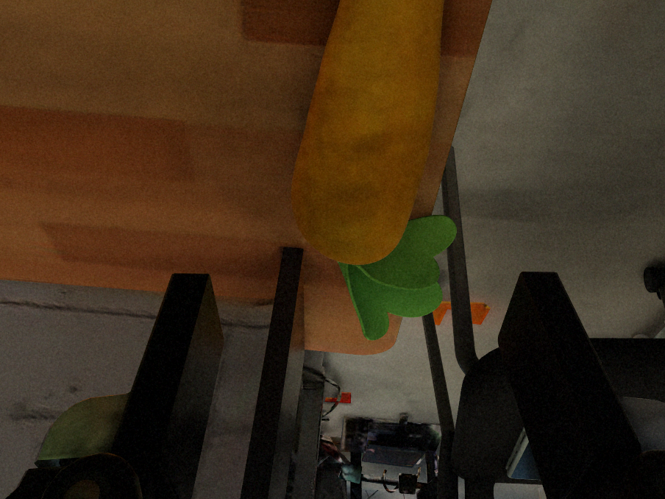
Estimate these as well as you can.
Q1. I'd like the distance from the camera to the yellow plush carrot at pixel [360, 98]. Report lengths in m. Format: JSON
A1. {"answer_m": 0.123}

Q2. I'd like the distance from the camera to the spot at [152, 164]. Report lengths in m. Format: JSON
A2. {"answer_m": 0.186}

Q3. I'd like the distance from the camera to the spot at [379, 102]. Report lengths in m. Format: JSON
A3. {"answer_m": 0.124}

